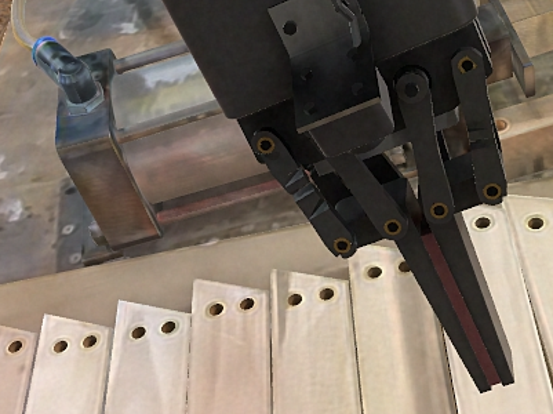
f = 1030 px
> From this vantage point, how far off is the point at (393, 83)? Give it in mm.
347 mm
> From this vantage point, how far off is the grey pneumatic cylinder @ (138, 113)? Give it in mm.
608 mm
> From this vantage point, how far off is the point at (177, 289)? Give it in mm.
615 mm
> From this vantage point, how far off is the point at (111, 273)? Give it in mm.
639 mm
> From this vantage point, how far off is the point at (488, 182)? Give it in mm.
349 mm
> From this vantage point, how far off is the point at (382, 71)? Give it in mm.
342 mm
